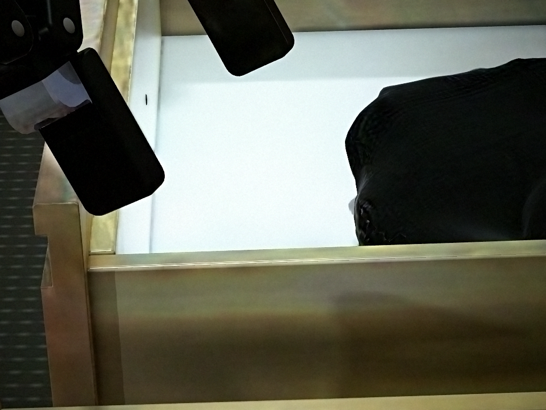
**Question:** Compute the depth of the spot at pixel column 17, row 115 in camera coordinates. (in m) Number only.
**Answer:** 0.359

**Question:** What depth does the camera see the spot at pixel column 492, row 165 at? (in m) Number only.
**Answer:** 0.892

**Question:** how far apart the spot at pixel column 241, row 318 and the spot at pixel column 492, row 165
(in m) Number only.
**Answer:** 0.260

